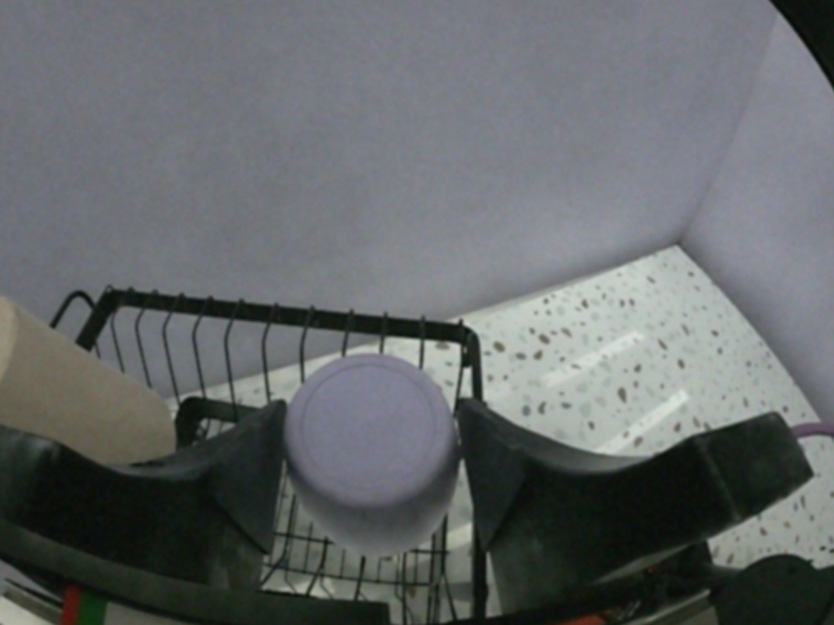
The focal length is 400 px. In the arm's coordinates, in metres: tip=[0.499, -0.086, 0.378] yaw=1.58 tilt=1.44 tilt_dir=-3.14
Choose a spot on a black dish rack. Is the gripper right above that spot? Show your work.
Black dish rack: at (268, 313)
Spot straight below the gripper: (378, 525)
Offset right in the image: about -0.065 m
Offset up in the image: about 0.092 m
Image right, in the arm's axes = (cos(yaw), sin(yaw)) = (cos(1.58), sin(1.58)) = (-0.009, 1.000)
Image up, in the arm's axes = (-sin(yaw), cos(yaw)) = (-1.000, -0.009)
Move = offset right * image right + offset up * image up = -0.065 * (-0.009, 1.000) + 0.092 * (-1.000, -0.009) = (-0.091, -0.066) m
New position = tip + move = (0.499, -0.086) + (-0.091, -0.066) = (0.408, -0.152) m
Distance to move = sqrt((-0.091)^2 + (-0.066)^2) = 0.112 m
Lined up (within 0.02 m)? 0.112 >= 0.02, so no
